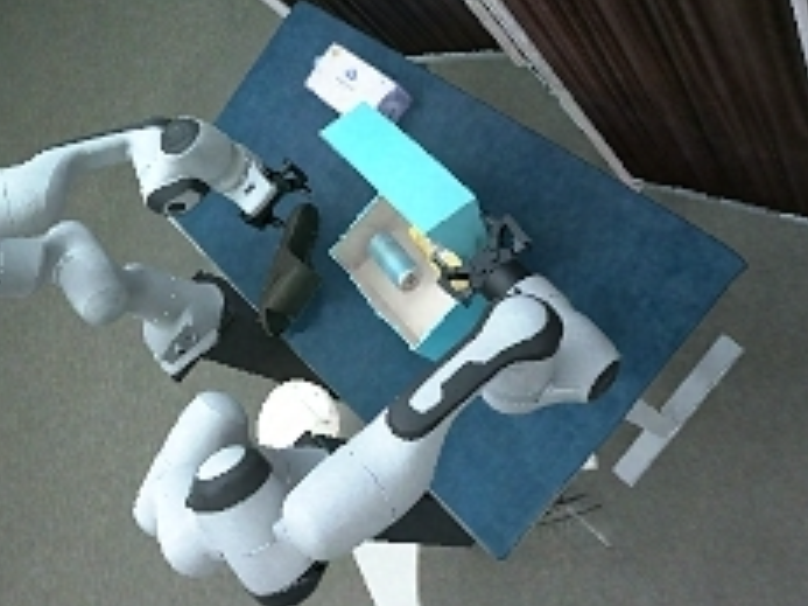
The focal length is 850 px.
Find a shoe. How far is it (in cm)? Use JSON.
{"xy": [278, 299], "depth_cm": 168.0}
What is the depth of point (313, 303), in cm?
175.0
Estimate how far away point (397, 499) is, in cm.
100.0
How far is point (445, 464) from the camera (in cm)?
148.6
